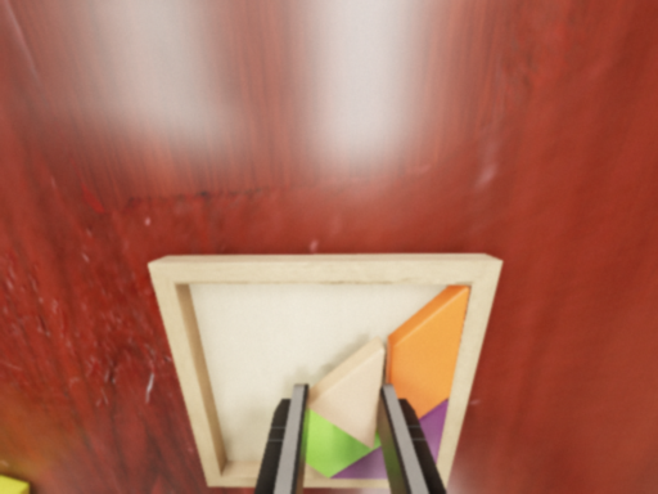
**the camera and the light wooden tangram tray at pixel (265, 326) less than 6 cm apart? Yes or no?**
no

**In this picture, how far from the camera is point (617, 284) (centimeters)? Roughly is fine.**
Roughly 10 cm from the viewpoint.

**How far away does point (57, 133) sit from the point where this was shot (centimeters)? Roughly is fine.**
Depth: 9 cm.

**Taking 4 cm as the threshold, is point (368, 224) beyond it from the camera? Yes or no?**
yes

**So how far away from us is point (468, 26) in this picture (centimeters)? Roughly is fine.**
Looks like 7 cm.

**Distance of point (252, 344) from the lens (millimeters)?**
Point (252, 344) sits about 109 mm away.

